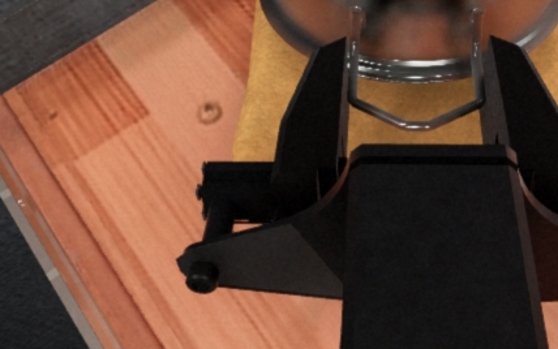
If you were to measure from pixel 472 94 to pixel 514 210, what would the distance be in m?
0.12

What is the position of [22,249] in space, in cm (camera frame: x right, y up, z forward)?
(-13.0, -3.8, 35.3)

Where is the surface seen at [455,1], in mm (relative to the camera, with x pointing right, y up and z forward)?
(47, 46, 180)

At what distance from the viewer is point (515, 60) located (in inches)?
6.42

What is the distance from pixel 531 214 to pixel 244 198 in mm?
64

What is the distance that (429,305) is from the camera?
9.5cm

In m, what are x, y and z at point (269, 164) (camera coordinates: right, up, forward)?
(-0.002, 0.002, 0.160)

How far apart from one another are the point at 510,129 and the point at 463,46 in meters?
0.05

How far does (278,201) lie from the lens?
148 mm

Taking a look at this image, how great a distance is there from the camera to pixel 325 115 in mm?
155

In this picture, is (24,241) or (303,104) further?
(24,241)

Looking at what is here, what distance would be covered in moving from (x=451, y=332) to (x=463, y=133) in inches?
5.06

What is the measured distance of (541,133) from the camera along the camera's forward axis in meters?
0.14

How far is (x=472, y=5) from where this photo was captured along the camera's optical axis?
0.594 ft

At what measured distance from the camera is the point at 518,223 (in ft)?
0.34

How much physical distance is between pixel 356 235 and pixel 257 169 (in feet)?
0.19

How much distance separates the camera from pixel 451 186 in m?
0.11

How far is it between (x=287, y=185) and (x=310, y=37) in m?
0.07

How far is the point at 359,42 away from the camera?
191mm
